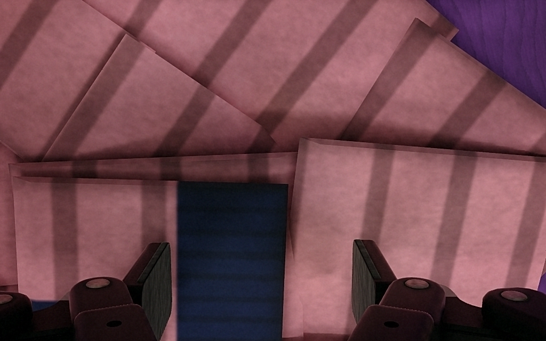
### distance camera point (263, 63)
Roughly is fine. Reply in plain English.
It's roughly 7 inches from the lens.

### Point (267, 282): less than 4 inches from camera? Reply YES or NO.
NO

### Find the depth of point (11, 266). Roughly is fine. Reply in plain English.
8 inches.

### From this vantage point, how far off is point (202, 187)? Roughly is fine. Reply in plain English.
The camera is 7 inches from point (202, 187).

### What's the 3D distance point (409, 272) to point (263, 63)? Roughly is fine. Reply in plain English.
I get 3 inches.

### Report the depth value at point (85, 143). Roughly is fine. Reply in plain English.
It's about 7 inches away.

### how far away is point (539, 61) from point (85, 143)
Roughly is fine. Reply in plain English.
Best guess: 6 inches.

